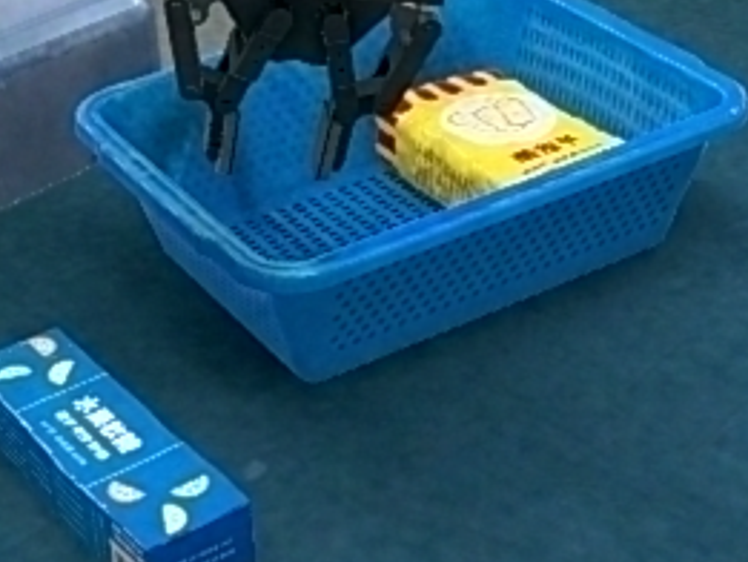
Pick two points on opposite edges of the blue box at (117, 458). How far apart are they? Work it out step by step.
Physical size ≈ 7.3 cm
Opposite edges: (57, 518), (157, 419)
Apparent size = √((157 - 57)² + (518 - 419)²) = 141 px
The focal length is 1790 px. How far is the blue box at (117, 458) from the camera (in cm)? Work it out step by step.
Distance from the camera = focal length × physical size / apparent size = 1790 × 7.3 / 141 = 92.7 cm
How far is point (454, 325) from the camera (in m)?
1.07
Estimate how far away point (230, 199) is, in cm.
118.4
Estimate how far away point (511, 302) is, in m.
1.08
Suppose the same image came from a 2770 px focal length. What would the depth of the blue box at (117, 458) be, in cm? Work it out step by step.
Distance from the camera = focal length × physical size / apparent size = 2770 × 7.3 / 141 = 143.4 cm
